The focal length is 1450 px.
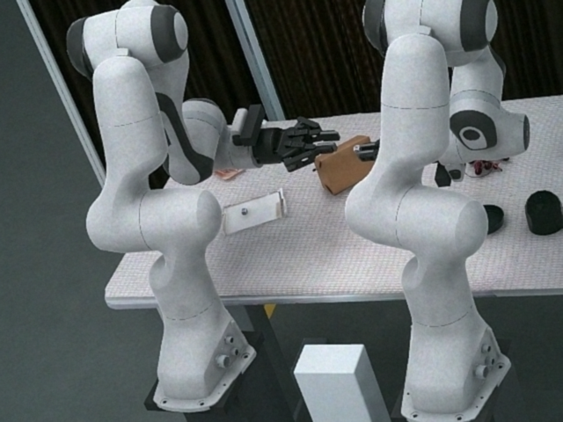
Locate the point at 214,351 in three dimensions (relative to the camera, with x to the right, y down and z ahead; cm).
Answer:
(-12.4, 25.9, 268.5)

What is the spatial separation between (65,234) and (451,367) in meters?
2.372

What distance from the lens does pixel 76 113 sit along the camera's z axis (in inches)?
141.71

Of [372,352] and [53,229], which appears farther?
[53,229]

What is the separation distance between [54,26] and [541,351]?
1.415 metres

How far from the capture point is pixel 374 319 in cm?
382.6

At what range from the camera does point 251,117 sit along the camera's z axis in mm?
2921

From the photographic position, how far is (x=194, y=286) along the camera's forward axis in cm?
264.2

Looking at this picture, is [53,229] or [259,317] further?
[53,229]

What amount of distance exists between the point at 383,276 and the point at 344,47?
0.851m

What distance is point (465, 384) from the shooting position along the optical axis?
96.34 inches

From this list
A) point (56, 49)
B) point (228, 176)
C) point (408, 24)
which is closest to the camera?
point (408, 24)

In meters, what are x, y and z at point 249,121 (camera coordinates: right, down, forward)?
(-0.064, -0.179, 2.915)

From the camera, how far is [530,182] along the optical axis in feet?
9.684

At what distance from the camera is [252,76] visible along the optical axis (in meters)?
3.664

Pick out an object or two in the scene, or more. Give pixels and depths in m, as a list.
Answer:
- white plastic tray [258,211]: 3.149 m
- black container [546,216]: 2.778 m

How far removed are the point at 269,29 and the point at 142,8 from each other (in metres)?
1.038

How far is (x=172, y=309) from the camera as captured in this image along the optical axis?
2.665m
